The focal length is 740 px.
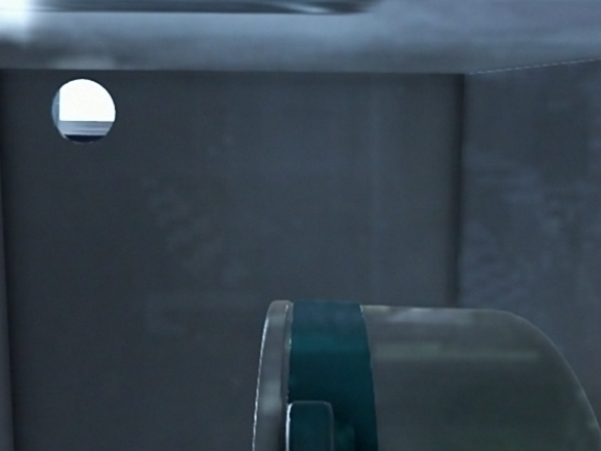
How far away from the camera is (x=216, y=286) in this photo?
36.7 cm

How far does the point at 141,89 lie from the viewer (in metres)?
0.351

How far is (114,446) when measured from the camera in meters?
0.382

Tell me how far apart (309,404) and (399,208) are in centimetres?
26.4

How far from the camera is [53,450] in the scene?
0.383 m

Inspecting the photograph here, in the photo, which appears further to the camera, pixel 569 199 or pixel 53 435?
pixel 53 435

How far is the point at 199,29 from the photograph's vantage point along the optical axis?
4.43 inches

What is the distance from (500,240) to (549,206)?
0.058 metres

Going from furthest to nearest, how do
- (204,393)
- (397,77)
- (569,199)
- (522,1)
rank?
(204,393)
(397,77)
(569,199)
(522,1)

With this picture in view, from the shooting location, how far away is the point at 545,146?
23.1 centimetres

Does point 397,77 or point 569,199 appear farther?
point 397,77

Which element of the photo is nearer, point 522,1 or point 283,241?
point 522,1

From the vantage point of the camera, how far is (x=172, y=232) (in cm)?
36.3

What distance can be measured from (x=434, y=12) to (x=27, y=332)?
33.3 centimetres

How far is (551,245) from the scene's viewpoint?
0.226m

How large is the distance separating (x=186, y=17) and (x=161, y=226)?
27.4 centimetres

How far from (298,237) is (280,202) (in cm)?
1.9

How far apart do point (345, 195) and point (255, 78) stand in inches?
2.77

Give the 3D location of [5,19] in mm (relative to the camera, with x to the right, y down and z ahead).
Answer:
(-40, -28, 101)

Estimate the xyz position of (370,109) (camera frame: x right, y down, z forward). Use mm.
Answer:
(33, -55, 352)

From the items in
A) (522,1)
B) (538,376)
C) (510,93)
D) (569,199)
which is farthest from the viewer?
(510,93)

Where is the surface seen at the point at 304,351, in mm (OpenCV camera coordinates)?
(1, 23, 137)

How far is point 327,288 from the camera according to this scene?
36.7 cm
